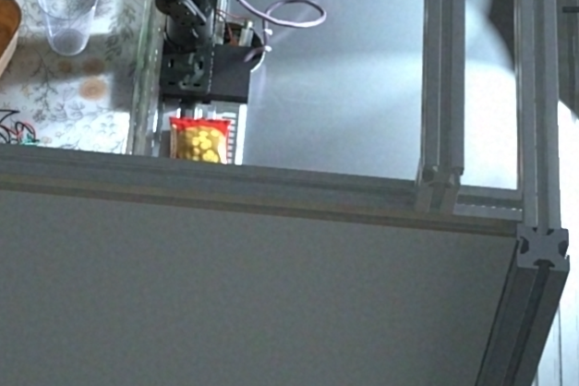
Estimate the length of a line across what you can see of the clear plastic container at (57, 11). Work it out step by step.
Real size ≈ 7.5 cm
Opposite edges: (43, 22), (95, 8)
Size in pixels = √((95 - 43)² + (22 - 8)²) = 54 px
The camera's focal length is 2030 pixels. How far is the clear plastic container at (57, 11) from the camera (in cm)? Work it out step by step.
Depth = focal length · real size / size in pixels = 2030 · 7.5 / 54 = 281.9 cm
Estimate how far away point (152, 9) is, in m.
2.904
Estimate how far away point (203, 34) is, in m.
2.770
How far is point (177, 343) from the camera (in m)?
1.677
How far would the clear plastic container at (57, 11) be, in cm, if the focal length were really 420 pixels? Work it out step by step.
Depth = focal length · real size / size in pixels = 420 · 7.5 / 54 = 58.3 cm
